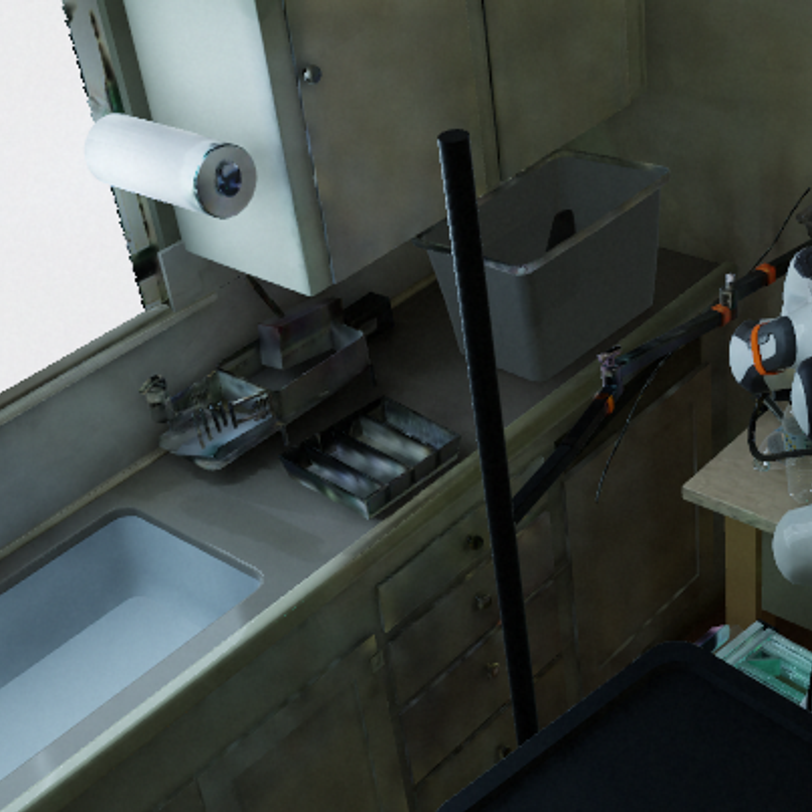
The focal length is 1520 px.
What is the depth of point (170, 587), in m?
2.662
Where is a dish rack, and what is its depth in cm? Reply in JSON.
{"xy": [273, 387], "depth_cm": 279.8}
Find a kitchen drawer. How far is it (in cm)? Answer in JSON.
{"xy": [401, 581], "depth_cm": 257.7}
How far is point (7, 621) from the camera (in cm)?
252.1
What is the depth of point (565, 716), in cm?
190.1
